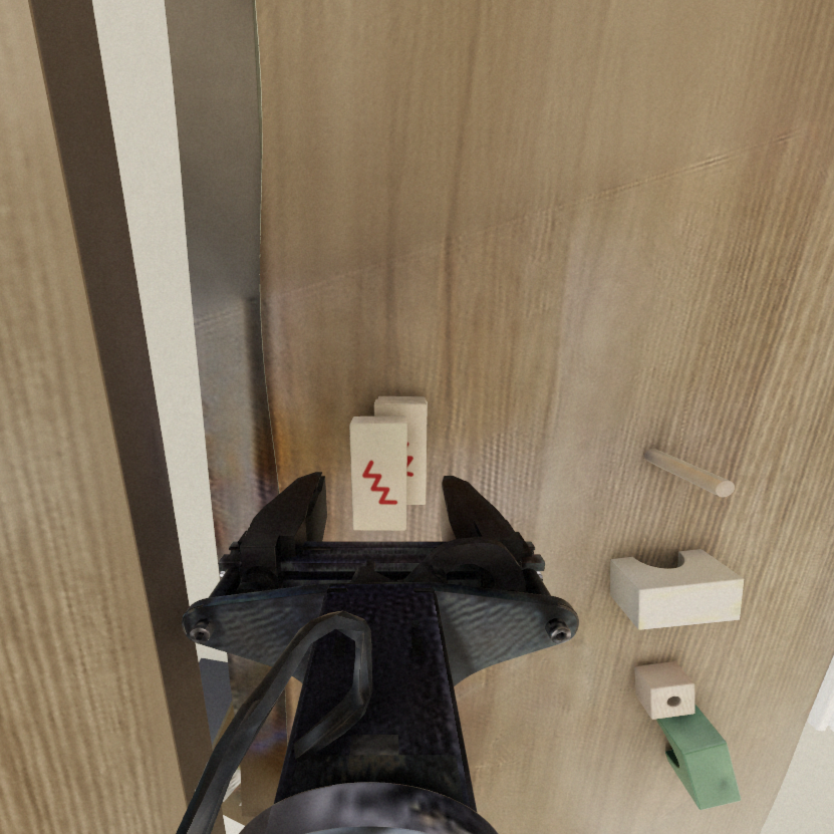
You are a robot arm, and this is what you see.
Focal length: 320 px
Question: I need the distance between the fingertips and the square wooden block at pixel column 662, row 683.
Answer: around 26.7 cm

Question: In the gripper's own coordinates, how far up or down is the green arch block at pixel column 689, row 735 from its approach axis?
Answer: down: 20.9 cm

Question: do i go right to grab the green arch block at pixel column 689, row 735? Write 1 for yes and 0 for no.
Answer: 1

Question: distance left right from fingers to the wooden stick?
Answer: right: 16.8 cm

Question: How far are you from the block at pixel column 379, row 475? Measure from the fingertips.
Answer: around 2.0 cm

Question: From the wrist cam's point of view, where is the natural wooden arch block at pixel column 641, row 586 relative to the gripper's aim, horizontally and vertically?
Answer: right: 15.9 cm and down: 8.0 cm

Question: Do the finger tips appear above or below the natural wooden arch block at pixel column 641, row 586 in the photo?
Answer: above

